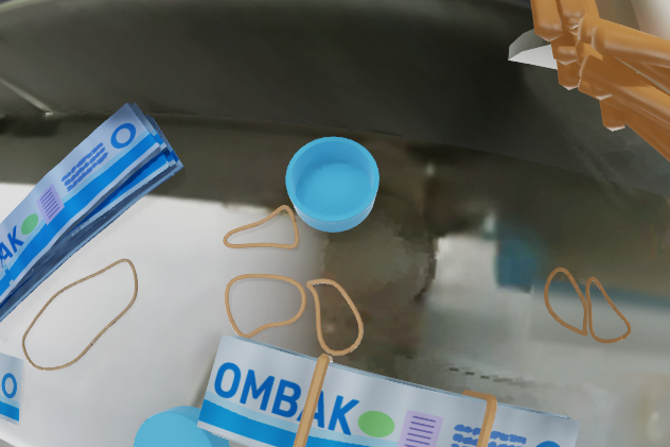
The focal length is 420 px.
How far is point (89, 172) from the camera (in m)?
0.153
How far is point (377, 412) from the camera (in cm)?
11.3
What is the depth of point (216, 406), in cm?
11.4
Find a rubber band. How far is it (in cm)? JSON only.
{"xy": [227, 297], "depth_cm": 15.3}
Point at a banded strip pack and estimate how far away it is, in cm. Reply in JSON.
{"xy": [515, 445], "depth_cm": 10.9}
